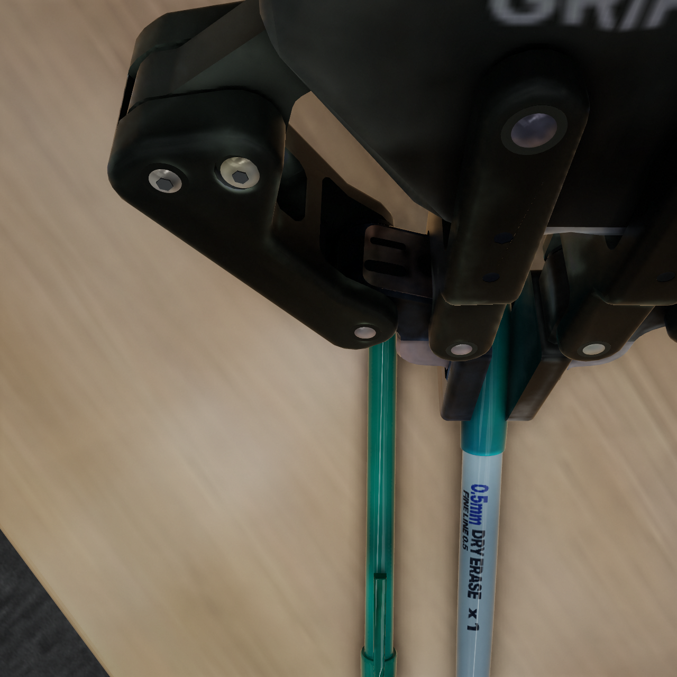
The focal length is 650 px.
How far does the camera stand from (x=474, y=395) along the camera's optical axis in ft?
0.482

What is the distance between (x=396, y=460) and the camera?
0.181 metres

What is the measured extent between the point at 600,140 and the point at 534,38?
1.8 centimetres

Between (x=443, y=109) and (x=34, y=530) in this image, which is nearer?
(x=443, y=109)

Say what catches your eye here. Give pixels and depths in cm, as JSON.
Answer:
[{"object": "teal-capped marker", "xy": [481, 578], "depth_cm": 16.9}]

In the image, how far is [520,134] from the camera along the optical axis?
7.0 centimetres

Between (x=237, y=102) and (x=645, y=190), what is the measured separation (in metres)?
0.055

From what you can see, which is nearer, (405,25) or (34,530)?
(405,25)

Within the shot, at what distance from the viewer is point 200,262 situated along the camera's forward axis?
0.176 m

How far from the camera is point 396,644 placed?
0.189m

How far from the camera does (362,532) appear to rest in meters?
0.184

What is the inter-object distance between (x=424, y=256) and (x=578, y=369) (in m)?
0.077

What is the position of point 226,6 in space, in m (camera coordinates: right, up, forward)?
(-0.016, 0.046, 0.090)

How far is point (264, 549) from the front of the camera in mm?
186

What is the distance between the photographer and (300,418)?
0.592 feet

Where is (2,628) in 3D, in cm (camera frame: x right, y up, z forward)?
(-66.4, -57.2, 128.8)
